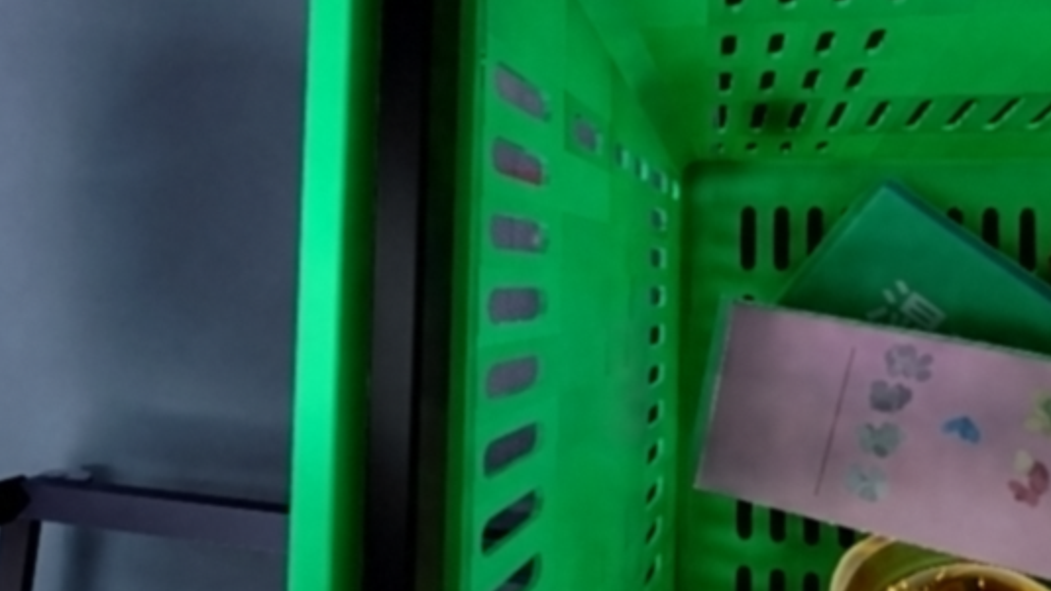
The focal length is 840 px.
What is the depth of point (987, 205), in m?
0.29
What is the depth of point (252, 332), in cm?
110.9
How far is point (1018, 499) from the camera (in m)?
0.20
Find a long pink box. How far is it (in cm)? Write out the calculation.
Pixel: (904, 397)
Edges: (906, 541), (949, 337)
Span in pixels = sqrt((949 - 906)^2 + (541 - 337)^2) = 208 px
Physical span: about 5.0 cm
Distance from the camera = focal length * physical span / span in pixels = 840 * 5.0 / 208 = 20.2 cm
